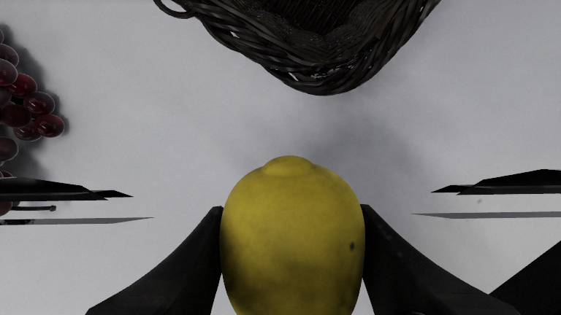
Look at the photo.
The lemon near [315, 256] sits 0.098 m from the camera.
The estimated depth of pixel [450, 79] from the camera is 0.215 m.
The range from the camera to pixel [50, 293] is 0.287 m.
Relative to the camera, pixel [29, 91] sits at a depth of 0.226 m.
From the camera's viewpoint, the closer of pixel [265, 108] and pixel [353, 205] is pixel [353, 205].
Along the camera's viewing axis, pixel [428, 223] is 0.243 m out.
